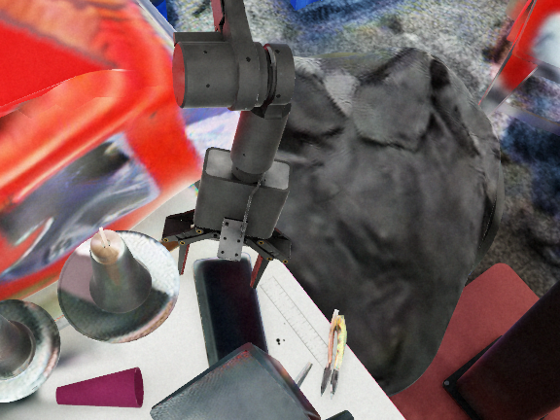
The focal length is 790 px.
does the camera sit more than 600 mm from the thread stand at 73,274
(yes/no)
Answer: Yes
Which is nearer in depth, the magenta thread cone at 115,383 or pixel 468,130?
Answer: The magenta thread cone at 115,383
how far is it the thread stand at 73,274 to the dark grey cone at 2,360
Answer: 123 mm
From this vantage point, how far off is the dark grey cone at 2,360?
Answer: 758 mm
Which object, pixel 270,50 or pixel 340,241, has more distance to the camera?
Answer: Pixel 340,241
